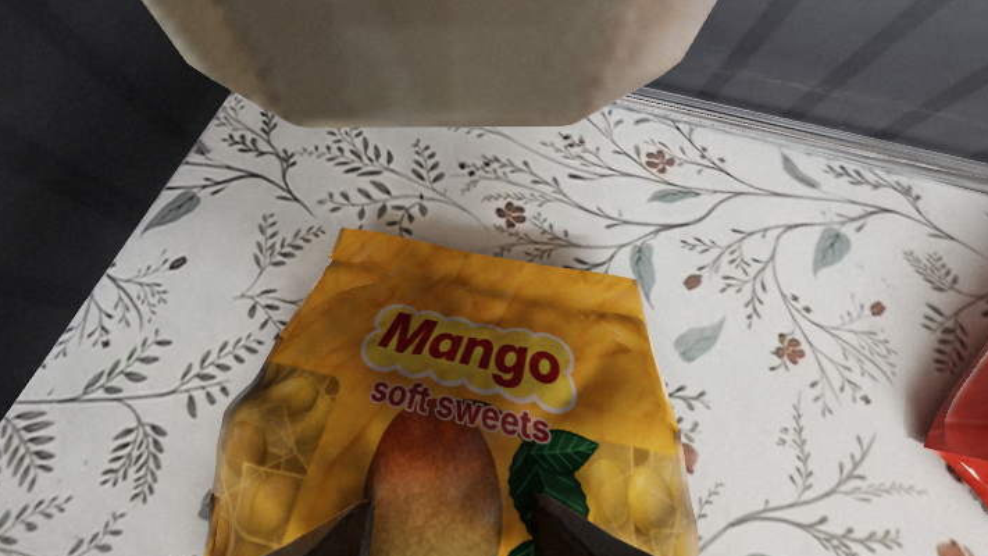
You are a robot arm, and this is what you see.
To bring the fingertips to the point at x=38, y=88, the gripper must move 200 millimeters left, 151 millimeters up and 68 millimeters forward.
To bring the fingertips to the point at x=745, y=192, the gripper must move 159 millimeters right, 107 millimeters up and 96 millimeters forward.
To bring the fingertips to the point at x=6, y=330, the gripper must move 234 millimeters left, 33 millimeters up and 90 millimeters forward.
